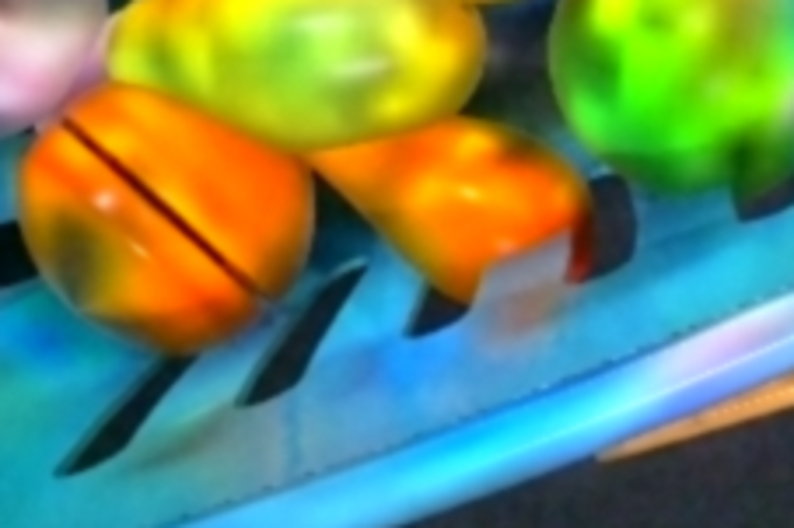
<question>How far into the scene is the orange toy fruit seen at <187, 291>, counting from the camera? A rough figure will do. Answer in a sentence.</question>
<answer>From where the picture was taken, the orange toy fruit seen at <187, 291> is about 27 centimetres away.</answer>
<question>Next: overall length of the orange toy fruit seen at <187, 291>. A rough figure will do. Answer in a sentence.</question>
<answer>From one end to the other, the orange toy fruit seen at <187, 291> is roughly 5 centimetres.</answer>
